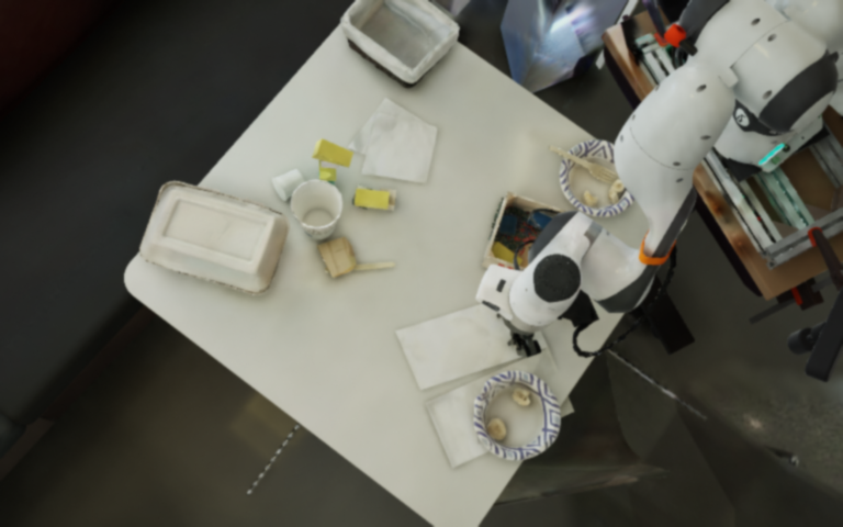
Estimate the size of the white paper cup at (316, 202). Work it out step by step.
Actual span ≈ 9.6 cm
Opposite edges: (303, 230), (327, 182)
Span in pixels = √((327 − 303)² + (230 − 182)²) = 54 px
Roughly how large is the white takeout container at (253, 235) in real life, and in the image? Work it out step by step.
Actual span ≈ 23.7 cm
Opposite edges: (150, 216), (280, 256)
Span in pixels = √((280 − 150)² + (256 − 216)²) = 136 px
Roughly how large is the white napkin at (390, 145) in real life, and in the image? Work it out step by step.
Actual span ≈ 14.8 cm
Opposite edges: (362, 129), (430, 168)
Span in pixels = √((430 − 362)² + (168 − 129)²) = 78 px
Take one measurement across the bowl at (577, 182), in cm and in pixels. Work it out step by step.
Actual span ≈ 13.3 cm
Opposite edges: (559, 177), (624, 210)
Span in pixels = √((624 − 559)² + (210 − 177)²) = 73 px
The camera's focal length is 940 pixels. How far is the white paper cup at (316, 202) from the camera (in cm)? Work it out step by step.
Depth = focal length × actual span ÷ span in pixels = 940 × 9.6 ÷ 54 = 167.1 cm
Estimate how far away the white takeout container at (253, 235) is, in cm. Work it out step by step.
Depth = focal length × actual span ÷ span in pixels = 940 × 23.7 ÷ 136 = 163.8 cm
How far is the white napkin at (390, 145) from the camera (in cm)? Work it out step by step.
Depth = focal length × actual span ÷ span in pixels = 940 × 14.8 ÷ 78 = 178.4 cm
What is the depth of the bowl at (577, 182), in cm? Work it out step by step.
Depth = focal length × actual span ÷ span in pixels = 940 × 13.3 ÷ 73 = 171.3 cm
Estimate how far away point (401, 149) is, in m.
1.764
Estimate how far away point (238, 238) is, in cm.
161.8
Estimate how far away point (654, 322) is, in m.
2.349
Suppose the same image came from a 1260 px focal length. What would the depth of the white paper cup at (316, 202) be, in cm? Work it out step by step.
Depth = focal length × actual span ÷ span in pixels = 1260 × 9.6 ÷ 54 = 224.0 cm
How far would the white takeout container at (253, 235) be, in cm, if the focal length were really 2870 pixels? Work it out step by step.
Depth = focal length × actual span ÷ span in pixels = 2870 × 23.7 ÷ 136 = 500.1 cm
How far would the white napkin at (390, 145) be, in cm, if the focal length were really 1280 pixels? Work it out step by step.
Depth = focal length × actual span ÷ span in pixels = 1280 × 14.8 ÷ 78 = 242.9 cm
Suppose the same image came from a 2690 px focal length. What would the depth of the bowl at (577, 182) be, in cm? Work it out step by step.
Depth = focal length × actual span ÷ span in pixels = 2690 × 13.3 ÷ 73 = 490.1 cm
